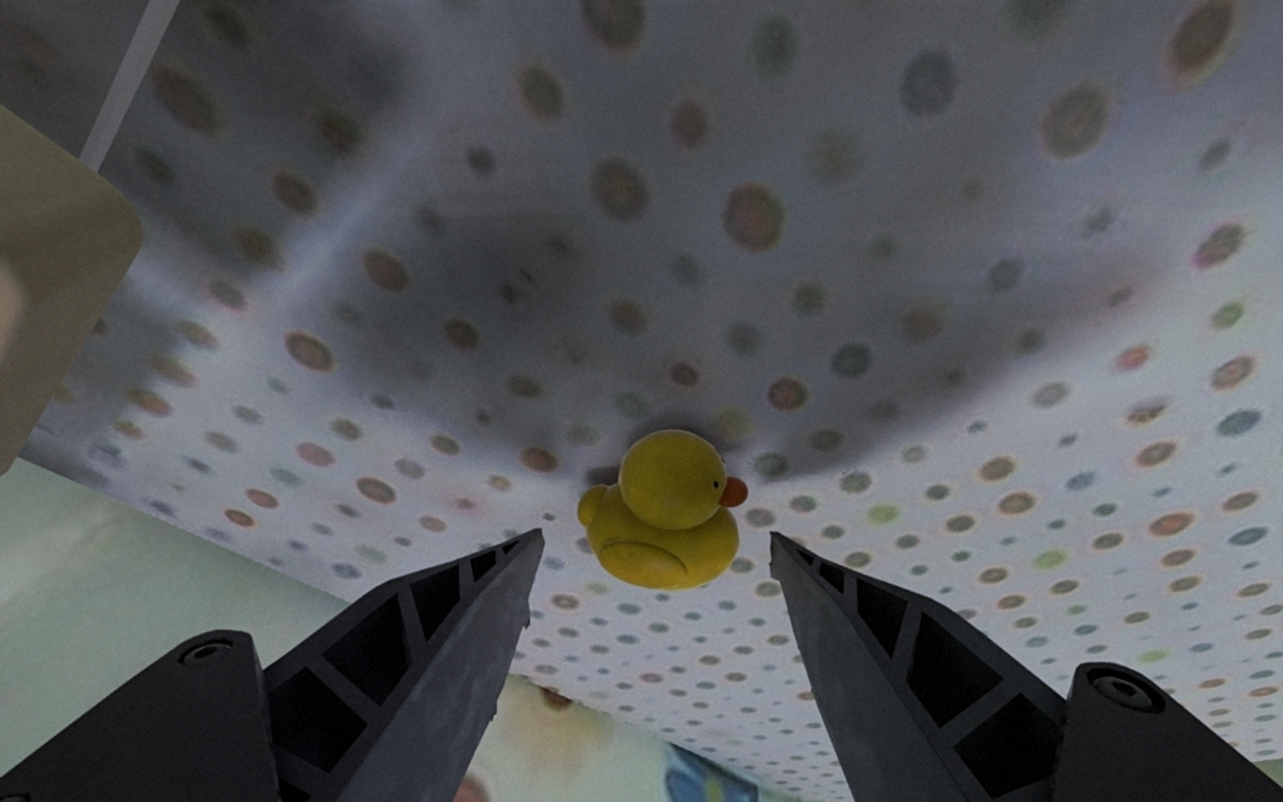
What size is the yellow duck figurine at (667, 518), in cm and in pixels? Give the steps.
Actual size ≈ 3.5 cm
Endpoints: (611, 574), (724, 464)
Size in pixels = sqrt((724 - 611)^2 + (574 - 464)^2) = 158 px
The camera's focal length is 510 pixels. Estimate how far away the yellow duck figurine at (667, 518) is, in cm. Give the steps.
Distance = focal length * actual size / size in pixels = 510 * 3.5 / 158 = 11.3 cm
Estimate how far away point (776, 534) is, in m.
0.113
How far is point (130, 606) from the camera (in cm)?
14.5
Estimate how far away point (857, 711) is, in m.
0.070
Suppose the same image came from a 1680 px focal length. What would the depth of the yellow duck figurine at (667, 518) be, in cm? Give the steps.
Distance = focal length * actual size / size in pixels = 1680 * 3.5 / 158 = 37.2 cm
